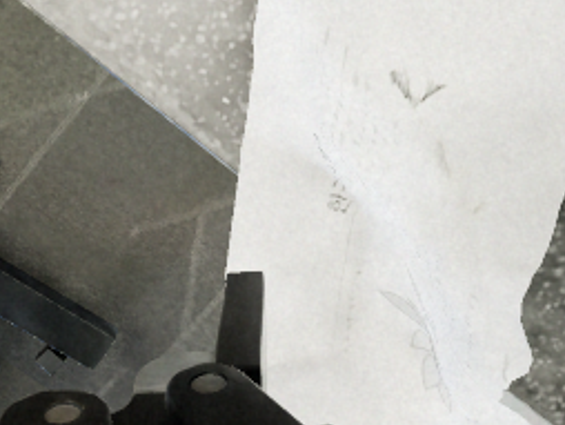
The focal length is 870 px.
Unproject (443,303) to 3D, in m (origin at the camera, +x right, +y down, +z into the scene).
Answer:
(0.036, 0.020, 0.197)

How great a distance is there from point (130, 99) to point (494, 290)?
0.99m

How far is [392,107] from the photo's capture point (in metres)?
0.18

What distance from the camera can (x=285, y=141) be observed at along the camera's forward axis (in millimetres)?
240

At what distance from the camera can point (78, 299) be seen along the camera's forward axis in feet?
3.99

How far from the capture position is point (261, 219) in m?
0.25

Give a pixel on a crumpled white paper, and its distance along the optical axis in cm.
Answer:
(381, 294), 25.7 cm

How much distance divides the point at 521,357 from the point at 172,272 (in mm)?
1052

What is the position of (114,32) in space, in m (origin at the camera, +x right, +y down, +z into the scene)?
(-0.045, -0.049, 0.233)

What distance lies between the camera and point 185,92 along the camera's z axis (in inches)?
9.40

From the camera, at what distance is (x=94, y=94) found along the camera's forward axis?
1.11 m

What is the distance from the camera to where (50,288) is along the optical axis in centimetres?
118.5

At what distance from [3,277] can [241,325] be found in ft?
3.52

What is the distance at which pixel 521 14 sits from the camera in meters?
0.17
